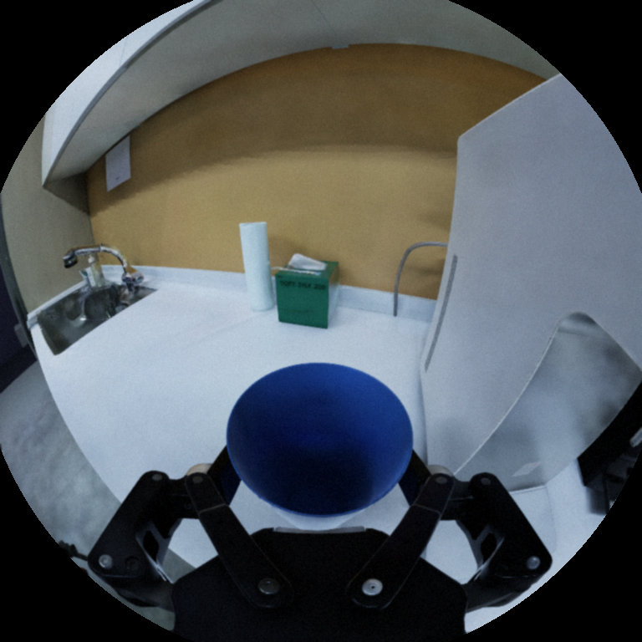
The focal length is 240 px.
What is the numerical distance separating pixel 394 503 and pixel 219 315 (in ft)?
1.773

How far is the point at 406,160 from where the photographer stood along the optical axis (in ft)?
1.342

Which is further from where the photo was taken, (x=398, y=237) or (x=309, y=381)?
(x=398, y=237)

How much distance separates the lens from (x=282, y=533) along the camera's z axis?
5.3 cm

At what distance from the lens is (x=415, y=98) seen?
0.322 m

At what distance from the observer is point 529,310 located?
104 millimetres

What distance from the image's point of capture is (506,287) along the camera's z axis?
133 mm

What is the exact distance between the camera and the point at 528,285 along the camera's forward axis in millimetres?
106

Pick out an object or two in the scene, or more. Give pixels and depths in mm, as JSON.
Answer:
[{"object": "green tissue box", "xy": [308, 293], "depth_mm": 481}, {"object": "hose", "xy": [396, 304], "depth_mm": 537}, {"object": "faucet", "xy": [69, 262], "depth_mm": 479}, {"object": "white paper towel roll", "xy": [260, 287], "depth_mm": 547}, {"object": "blue cup", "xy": [361, 439], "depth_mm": 149}]

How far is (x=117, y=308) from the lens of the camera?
71.4 cm

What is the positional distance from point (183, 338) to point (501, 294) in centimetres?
55.6

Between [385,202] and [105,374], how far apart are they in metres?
0.720

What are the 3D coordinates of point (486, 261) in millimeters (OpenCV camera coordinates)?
(143, -52, 166)

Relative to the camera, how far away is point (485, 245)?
16.8 cm

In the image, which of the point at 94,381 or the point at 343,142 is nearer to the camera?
the point at 94,381

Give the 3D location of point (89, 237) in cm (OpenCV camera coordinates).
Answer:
(-147.5, -52.9, 92.9)

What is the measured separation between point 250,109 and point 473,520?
78.9cm

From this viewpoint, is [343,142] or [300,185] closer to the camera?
[343,142]
